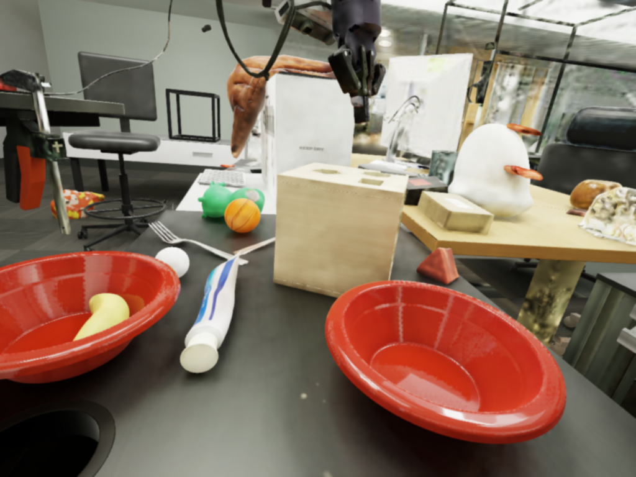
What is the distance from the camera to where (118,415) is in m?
0.219

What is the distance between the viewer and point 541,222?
0.733m

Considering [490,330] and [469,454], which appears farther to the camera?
[490,330]

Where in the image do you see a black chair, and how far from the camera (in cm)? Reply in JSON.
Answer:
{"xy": [132, 141], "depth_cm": 189.0}

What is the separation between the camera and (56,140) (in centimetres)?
47.4

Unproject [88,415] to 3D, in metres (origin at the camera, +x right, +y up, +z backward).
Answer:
(-0.157, -0.122, -0.218)

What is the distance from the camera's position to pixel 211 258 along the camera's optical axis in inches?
18.28

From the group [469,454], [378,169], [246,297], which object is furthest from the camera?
[378,169]

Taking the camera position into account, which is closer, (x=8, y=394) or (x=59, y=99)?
(x=8, y=394)

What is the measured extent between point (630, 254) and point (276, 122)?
0.926m

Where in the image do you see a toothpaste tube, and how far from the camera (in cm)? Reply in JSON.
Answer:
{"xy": [209, 312], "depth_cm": 28.9}

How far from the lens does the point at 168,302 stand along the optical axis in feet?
0.860

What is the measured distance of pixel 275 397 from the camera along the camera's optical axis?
0.244 metres

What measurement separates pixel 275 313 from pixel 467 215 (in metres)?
0.431

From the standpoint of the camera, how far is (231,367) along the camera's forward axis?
0.269 m

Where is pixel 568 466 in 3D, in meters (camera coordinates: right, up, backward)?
(0.169, -0.153, -0.214)

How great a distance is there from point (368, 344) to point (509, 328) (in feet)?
0.400

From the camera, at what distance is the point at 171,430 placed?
212 millimetres

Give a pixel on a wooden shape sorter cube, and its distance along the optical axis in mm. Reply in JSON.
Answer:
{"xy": [358, 240], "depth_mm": 358}

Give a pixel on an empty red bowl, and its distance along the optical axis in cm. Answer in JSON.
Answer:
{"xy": [454, 357], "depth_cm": 30.0}

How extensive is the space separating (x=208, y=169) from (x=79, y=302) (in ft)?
4.635
